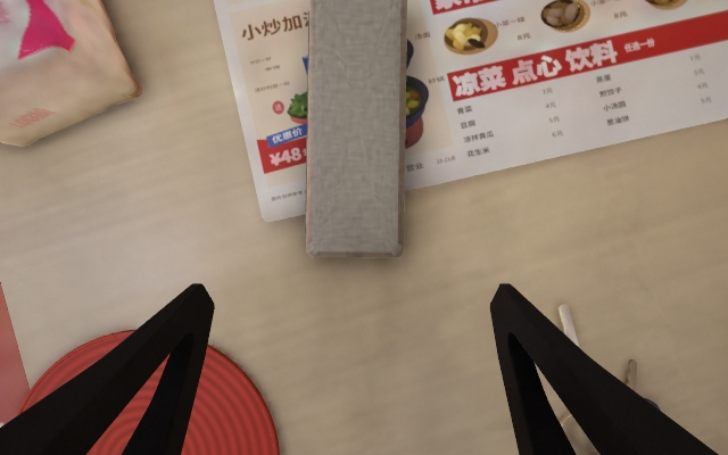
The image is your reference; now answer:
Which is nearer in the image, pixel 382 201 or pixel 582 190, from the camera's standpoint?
pixel 382 201

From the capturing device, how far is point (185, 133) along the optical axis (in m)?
0.212

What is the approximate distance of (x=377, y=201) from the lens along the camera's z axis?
0.604 feet

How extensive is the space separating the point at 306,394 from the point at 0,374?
0.204 meters

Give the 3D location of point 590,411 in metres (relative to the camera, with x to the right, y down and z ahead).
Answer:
(0.047, 0.038, 0.065)

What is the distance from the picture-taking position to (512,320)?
9.5 cm

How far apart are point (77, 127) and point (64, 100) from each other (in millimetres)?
26

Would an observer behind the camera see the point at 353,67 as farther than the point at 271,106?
No

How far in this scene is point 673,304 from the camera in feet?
0.696

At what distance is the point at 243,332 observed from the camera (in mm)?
211

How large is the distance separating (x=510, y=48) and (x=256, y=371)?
10.87 inches

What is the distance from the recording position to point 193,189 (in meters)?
0.212

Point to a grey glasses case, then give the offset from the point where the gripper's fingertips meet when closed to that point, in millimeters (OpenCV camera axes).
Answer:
(374, 130), offset (11, -80, 76)

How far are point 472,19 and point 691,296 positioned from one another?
0.780 feet

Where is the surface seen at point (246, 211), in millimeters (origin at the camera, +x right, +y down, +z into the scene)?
(-79, -11, 212)

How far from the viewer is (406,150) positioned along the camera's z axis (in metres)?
0.211

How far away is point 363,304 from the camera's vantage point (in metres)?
0.211
